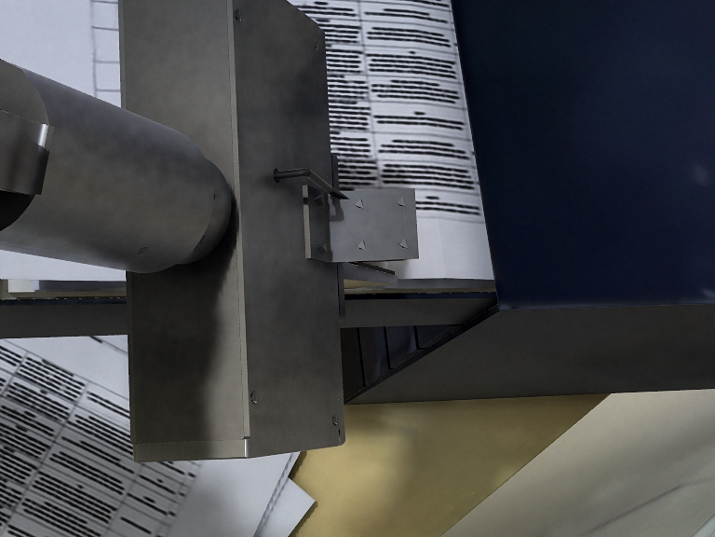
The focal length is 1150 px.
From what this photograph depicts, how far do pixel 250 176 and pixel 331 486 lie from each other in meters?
0.441

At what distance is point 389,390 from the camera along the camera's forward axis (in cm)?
76.3

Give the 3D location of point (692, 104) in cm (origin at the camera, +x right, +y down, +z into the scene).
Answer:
(18.9, -9.2, 64.8)

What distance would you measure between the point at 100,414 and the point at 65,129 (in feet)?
1.581

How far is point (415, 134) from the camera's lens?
1.985ft

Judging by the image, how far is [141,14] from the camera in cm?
39.2

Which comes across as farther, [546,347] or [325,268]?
[546,347]

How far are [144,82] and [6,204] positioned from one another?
0.122 meters

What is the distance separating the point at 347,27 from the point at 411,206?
206 millimetres

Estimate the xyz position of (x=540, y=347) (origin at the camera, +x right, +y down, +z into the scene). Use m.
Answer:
(0.108, 0.046, 0.676)

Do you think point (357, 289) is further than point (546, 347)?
No

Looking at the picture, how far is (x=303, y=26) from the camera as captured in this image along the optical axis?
0.438 m

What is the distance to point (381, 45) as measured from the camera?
61.7 centimetres

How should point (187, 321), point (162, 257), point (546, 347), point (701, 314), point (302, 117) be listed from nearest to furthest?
point (162, 257) < point (187, 321) < point (302, 117) < point (701, 314) < point (546, 347)

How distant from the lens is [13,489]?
2.319 feet

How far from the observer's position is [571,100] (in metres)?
0.622

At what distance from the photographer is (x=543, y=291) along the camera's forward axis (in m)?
0.580

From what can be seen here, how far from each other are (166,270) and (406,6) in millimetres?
303

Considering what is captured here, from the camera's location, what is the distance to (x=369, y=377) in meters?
0.747

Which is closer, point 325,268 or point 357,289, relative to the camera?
point 325,268

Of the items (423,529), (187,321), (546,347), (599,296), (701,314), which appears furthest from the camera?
(423,529)

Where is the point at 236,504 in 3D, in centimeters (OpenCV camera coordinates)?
(-7.9, 15.3, 74.5)

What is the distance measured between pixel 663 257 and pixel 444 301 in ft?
0.414
